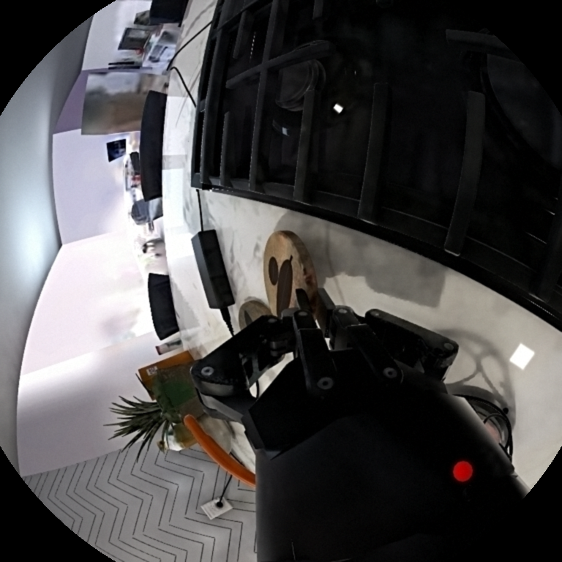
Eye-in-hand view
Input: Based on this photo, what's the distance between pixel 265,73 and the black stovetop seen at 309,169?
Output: It comes to 11.3 cm.
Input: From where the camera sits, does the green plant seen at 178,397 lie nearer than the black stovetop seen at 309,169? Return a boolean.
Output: false
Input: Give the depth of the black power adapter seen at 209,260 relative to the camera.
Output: Depth: 33.3 cm.
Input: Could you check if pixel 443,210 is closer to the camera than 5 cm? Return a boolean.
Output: false
